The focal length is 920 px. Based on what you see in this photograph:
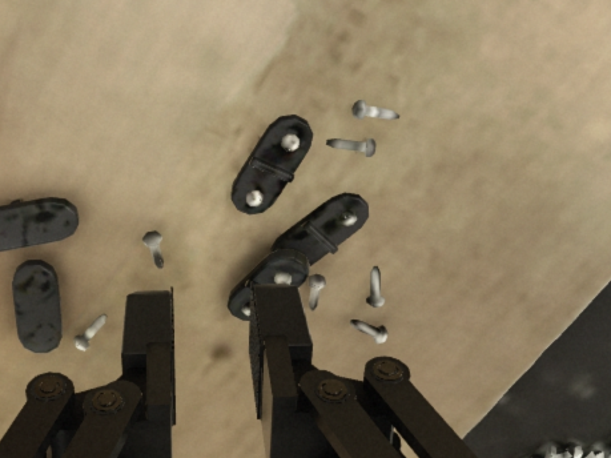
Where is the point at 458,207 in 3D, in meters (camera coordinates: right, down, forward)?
(0.031, -0.005, 0.196)

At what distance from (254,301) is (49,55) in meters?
0.059

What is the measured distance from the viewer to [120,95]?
172mm

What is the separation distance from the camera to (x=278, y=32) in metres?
0.170

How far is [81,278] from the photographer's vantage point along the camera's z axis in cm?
19.6

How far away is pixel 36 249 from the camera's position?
190 millimetres

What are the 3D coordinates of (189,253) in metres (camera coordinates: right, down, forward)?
(-0.025, 0.005, 0.196)

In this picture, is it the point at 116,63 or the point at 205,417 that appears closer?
the point at 116,63

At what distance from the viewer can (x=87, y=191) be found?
18.4 cm

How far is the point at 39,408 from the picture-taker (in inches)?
5.61

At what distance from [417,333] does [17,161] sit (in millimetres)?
97

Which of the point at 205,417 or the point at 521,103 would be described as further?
the point at 205,417

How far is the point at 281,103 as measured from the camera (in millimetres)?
178

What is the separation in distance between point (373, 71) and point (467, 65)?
1.8cm

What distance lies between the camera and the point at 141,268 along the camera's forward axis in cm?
19.7

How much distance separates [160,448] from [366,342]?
0.248ft

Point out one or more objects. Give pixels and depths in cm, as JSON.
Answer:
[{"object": "cord clamp", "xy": [21, 229], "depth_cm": 18.2}]
